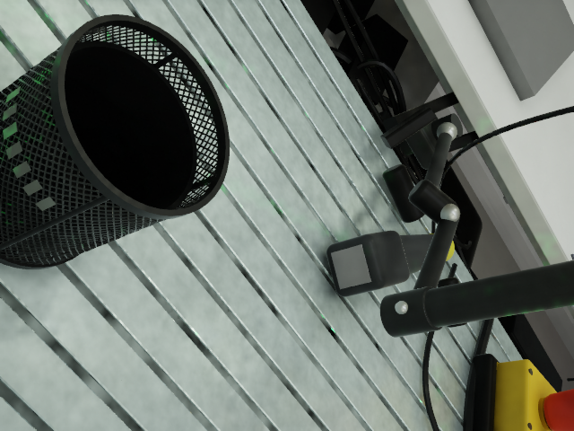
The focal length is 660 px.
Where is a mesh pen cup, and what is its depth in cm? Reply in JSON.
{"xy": [112, 122], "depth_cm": 32.2}
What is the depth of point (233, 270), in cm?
41.5
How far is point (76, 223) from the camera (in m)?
0.262
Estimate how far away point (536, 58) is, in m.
0.735
